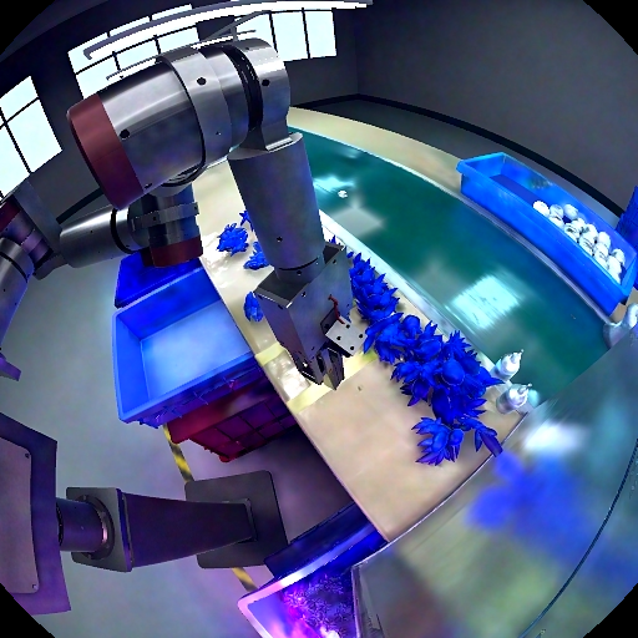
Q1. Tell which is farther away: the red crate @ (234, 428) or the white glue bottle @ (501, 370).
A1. the red crate

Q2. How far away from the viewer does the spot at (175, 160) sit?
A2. 108 mm

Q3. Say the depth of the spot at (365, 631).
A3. 115 mm

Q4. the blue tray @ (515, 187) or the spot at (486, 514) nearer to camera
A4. the spot at (486, 514)

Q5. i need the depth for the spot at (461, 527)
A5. 194 mm

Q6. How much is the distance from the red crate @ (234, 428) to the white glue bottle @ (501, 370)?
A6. 892 mm

